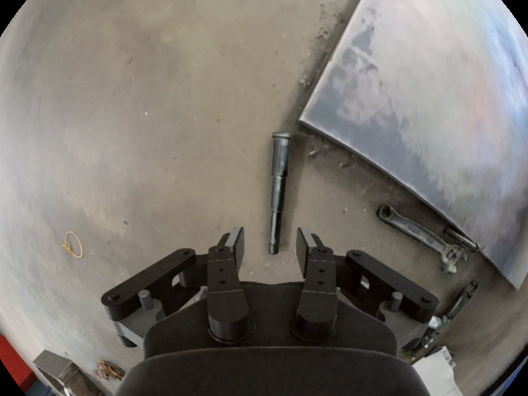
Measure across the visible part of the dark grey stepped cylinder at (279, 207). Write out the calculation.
Actual span ≈ 15.8 cm
Opposite edges: (278, 253), (281, 132)
Span in the image = √((281 − 278)² + (253 − 132)²) = 121 px
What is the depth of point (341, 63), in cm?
22.6
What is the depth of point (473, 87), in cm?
21.2
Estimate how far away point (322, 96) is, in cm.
23.7
